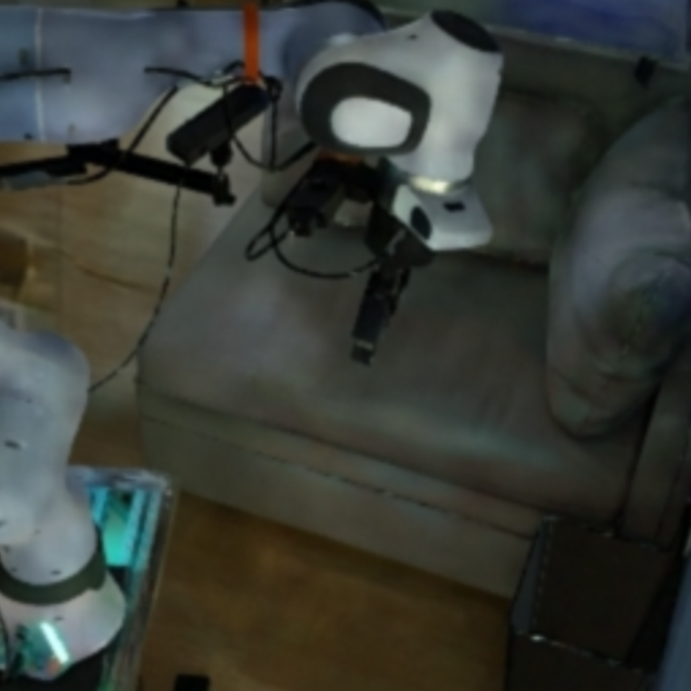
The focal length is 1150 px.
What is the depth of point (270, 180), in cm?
251.5
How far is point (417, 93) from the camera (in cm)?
97.3
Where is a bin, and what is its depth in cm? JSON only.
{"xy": [591, 605], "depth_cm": 222.0}
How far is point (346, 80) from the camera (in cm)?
95.5
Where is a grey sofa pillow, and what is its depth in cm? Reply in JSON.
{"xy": [610, 333], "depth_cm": 198.3}
